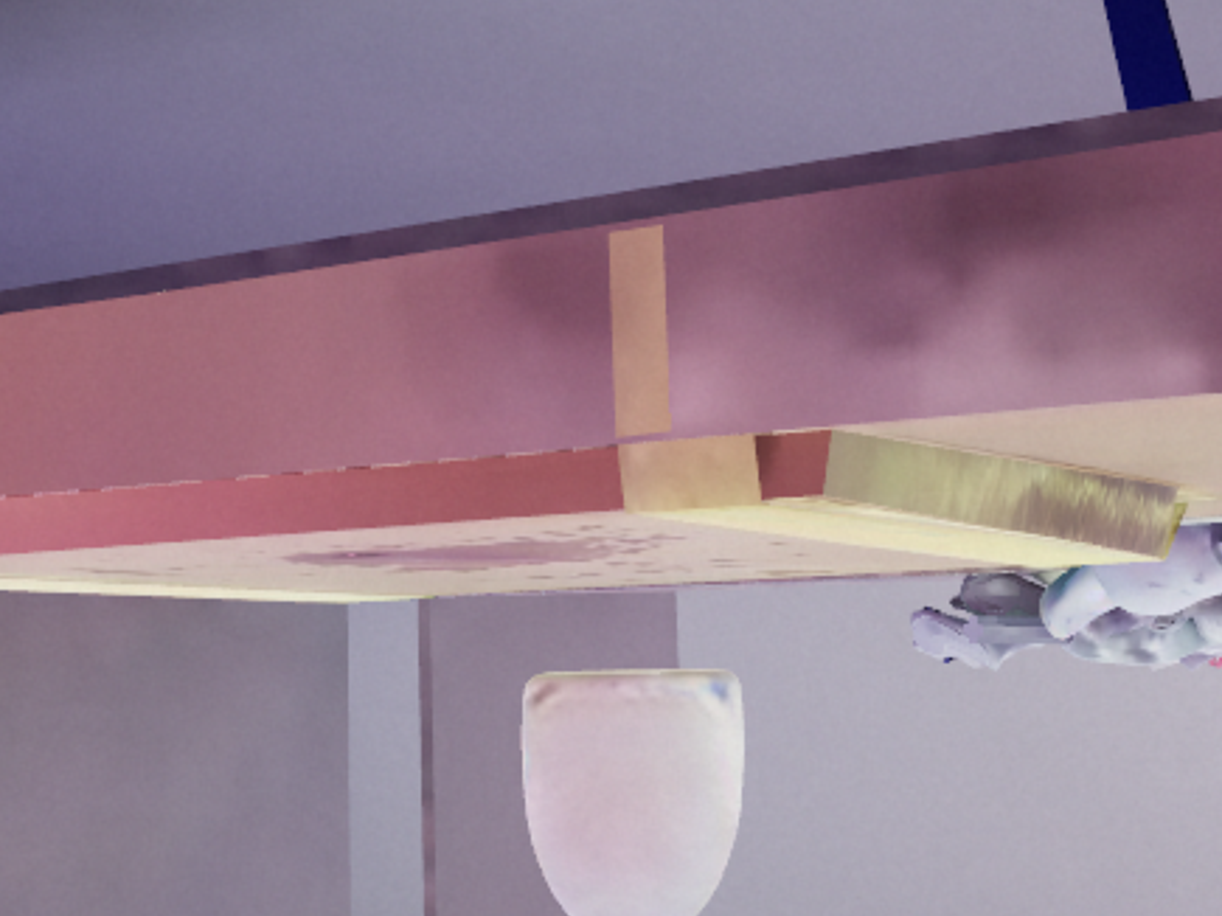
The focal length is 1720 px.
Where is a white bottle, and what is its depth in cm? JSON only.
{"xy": [661, 762], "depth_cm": 36.9}
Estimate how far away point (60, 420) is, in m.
0.23
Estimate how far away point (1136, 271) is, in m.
0.17
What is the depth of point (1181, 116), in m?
0.46
